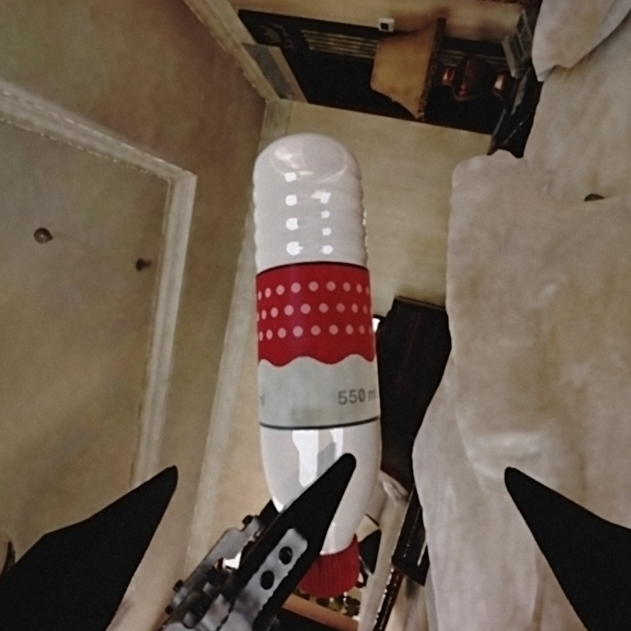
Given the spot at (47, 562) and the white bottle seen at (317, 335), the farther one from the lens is the white bottle seen at (317, 335).
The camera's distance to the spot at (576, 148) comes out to 0.899 m.
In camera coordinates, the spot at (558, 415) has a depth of 0.343 m.
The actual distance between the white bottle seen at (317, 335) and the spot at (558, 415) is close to 0.326 m.
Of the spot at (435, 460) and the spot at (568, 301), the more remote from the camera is the spot at (435, 460).
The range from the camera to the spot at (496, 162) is 1.190 m.
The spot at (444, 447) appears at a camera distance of 1.109 m.
